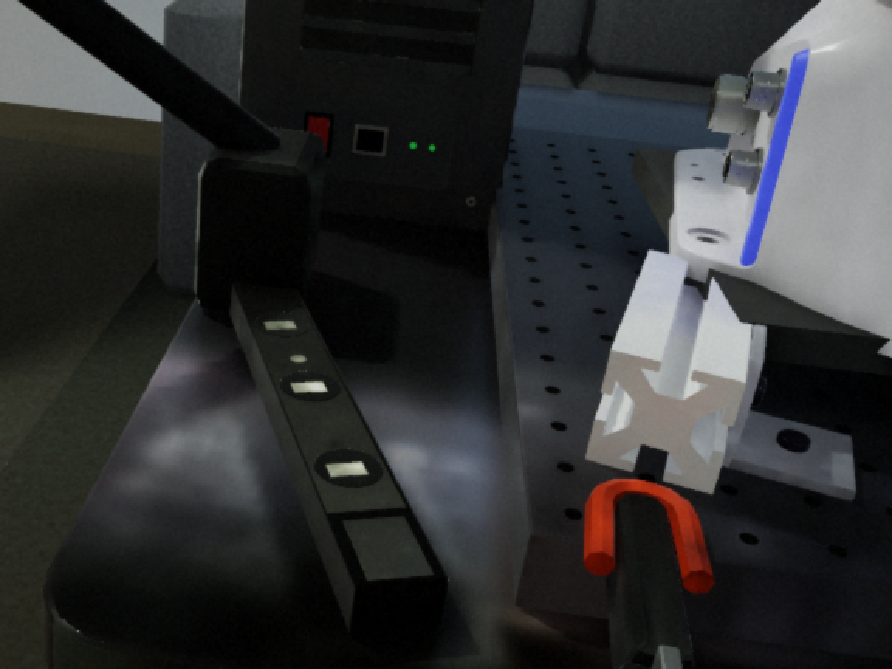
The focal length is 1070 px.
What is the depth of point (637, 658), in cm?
25.5
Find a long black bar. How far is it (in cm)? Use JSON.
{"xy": [409, 589], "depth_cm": 29.1}
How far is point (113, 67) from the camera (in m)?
0.42
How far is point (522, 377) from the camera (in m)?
0.39
